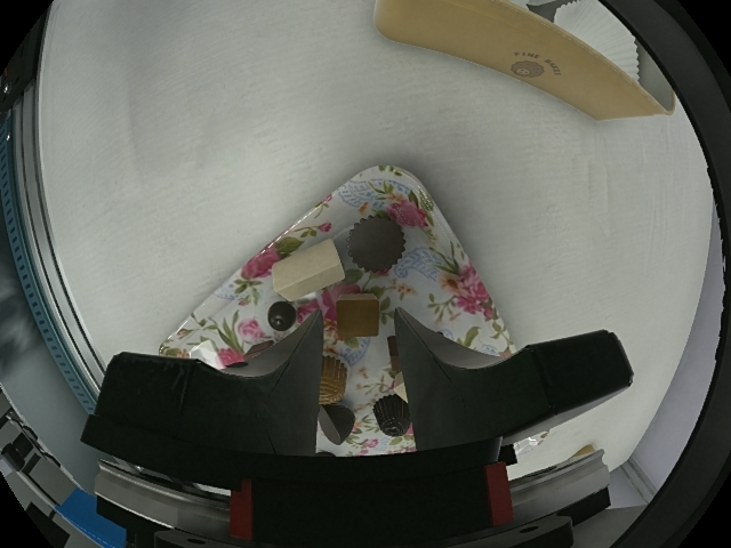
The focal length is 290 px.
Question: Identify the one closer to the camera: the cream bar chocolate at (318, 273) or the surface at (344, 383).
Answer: It's the cream bar chocolate at (318, 273).

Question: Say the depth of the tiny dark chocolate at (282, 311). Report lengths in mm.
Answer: It's 153 mm away.

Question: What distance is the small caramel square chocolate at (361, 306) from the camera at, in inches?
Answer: About 6 in.

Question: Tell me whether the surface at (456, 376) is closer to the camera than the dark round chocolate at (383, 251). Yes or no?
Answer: Yes.

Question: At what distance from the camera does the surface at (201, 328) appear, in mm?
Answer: Maybe 159 mm.

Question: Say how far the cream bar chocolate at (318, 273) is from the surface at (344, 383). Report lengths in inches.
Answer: Somewhere around 3 in.

